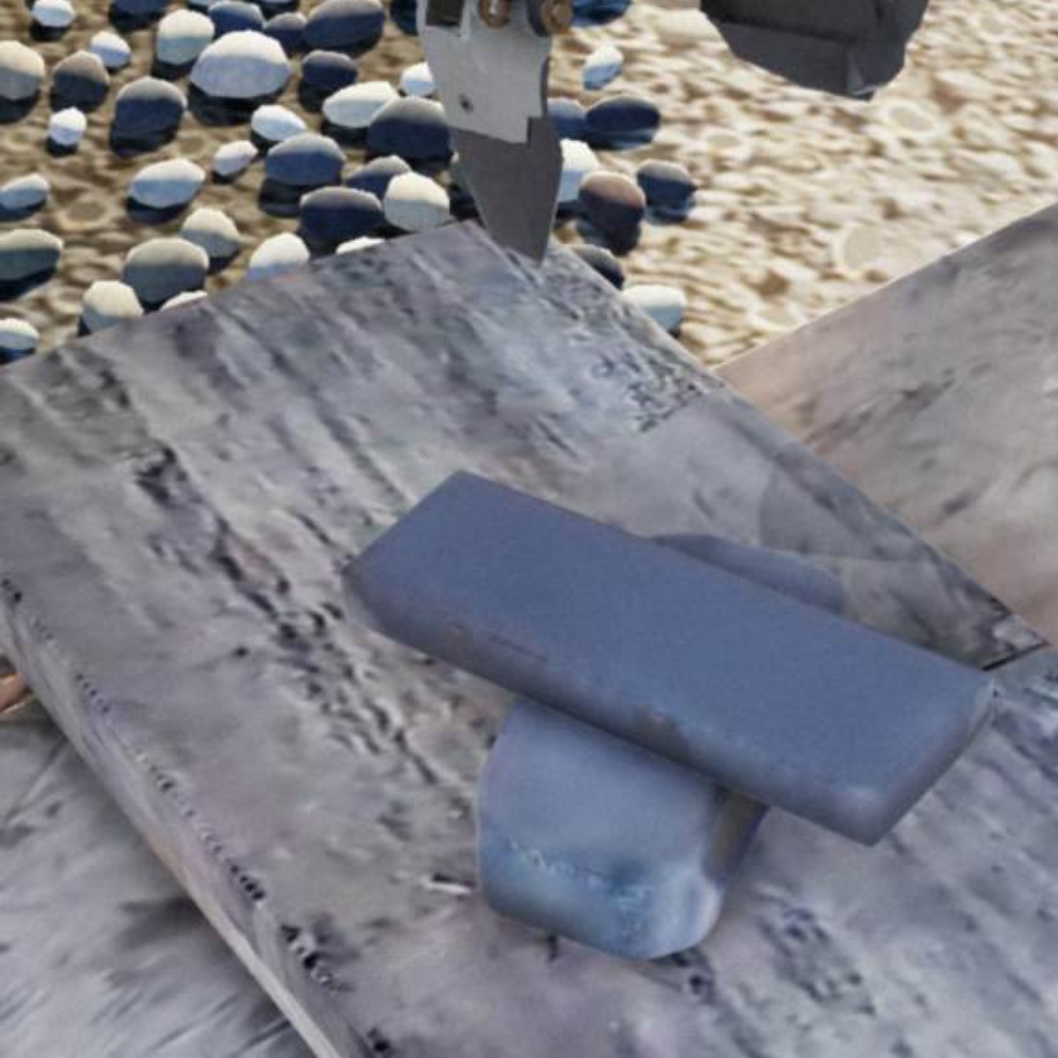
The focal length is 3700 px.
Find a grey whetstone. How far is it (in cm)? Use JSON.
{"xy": [561, 862], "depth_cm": 80.4}
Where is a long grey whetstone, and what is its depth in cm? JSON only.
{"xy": [724, 685], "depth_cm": 82.0}
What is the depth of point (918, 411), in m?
1.02
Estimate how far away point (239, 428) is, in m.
0.97
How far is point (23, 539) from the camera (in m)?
0.94
